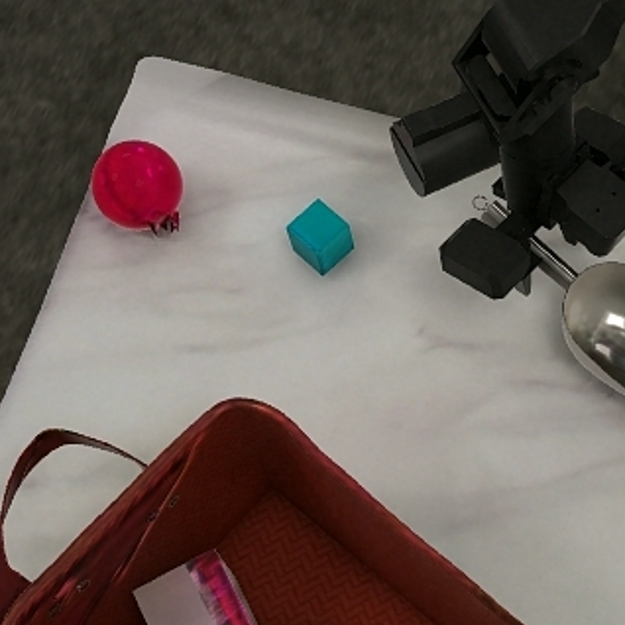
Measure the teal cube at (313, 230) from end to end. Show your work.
Physical size ≈ 5.5 cm
Edges: (298, 215), (342, 259)
Apparent size = √((342 - 298)² + (259 - 215)²) = 62 px
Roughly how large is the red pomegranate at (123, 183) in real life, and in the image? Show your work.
Physical size ≈ 7.9 cm
Edges: (90, 179), (182, 192)
Apparent size = √((182 - 90)² + (192 - 179)²) = 93 px
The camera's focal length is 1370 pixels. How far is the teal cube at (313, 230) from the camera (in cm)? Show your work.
Depth = focal length × physical size / apparent size = 1370 × 5.5 / 62 = 121.5 cm
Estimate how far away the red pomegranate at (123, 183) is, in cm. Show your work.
Depth = focal length × physical size / apparent size = 1370 × 7.9 / 93 = 116.4 cm
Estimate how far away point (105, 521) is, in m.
0.94
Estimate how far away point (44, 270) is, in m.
2.07
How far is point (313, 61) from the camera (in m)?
2.19
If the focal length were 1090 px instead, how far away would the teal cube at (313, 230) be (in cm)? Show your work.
Depth = focal length × physical size / apparent size = 1090 × 5.5 / 62 = 96.7 cm
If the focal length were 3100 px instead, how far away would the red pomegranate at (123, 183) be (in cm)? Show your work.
Depth = focal length × physical size / apparent size = 3100 × 7.9 / 93 = 263.3 cm
